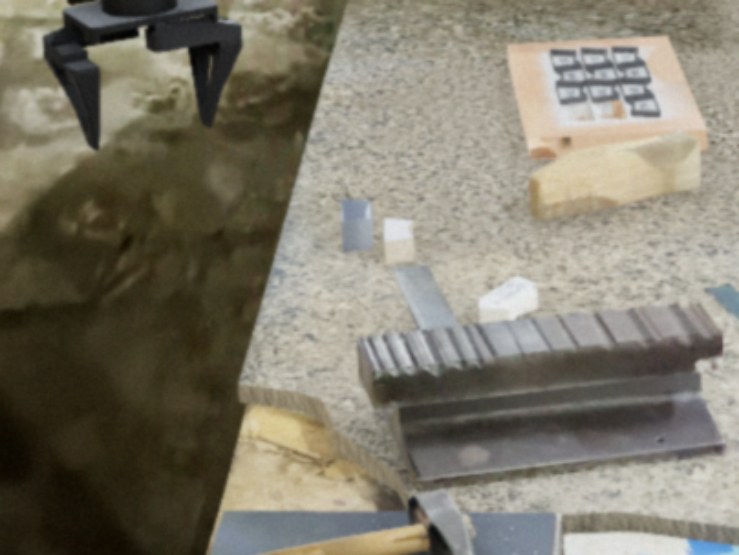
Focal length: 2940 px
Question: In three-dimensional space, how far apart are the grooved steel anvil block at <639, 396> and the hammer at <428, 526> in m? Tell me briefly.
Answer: My estimate is 0.23 m.

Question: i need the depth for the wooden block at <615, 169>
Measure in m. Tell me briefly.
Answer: Looks like 2.20 m.

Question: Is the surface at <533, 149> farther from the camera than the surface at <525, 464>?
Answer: yes

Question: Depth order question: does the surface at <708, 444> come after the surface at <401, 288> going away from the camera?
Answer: no

